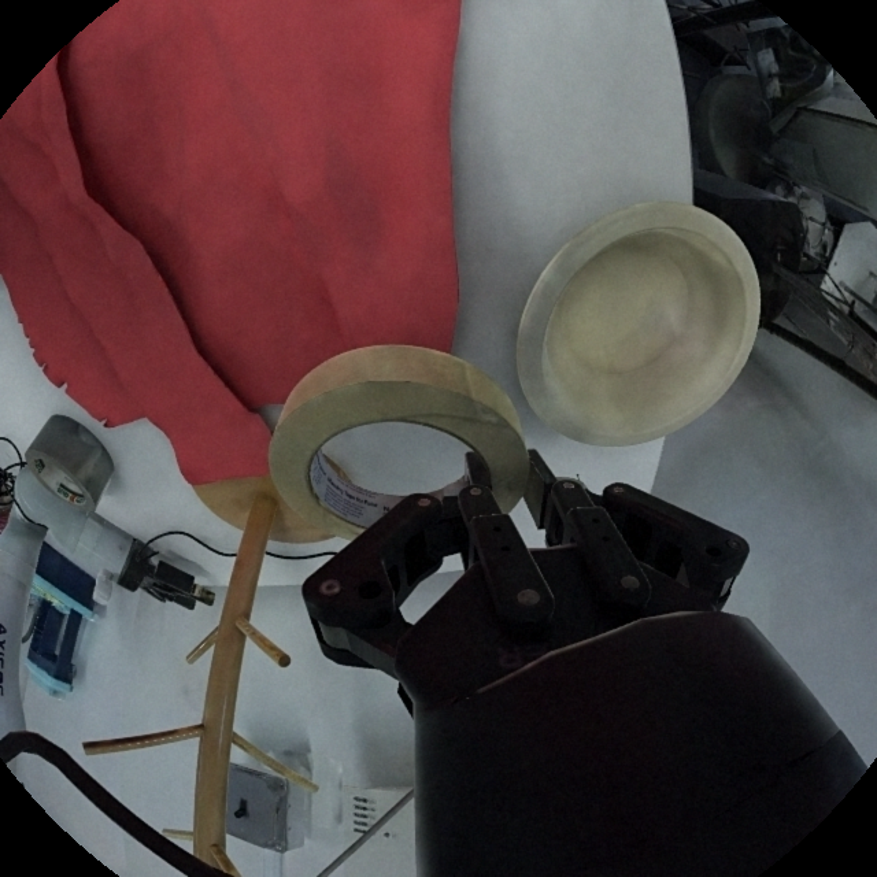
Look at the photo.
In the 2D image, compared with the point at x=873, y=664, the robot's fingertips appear higher.
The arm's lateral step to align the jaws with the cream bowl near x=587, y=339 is 0.066 metres to the right.
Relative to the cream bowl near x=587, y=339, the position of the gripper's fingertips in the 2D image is lower.
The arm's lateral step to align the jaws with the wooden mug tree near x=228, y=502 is 0.224 metres to the left.
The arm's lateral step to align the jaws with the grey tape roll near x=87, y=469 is 0.367 metres to the left.
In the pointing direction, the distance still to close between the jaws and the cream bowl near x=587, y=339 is 0.061 metres.
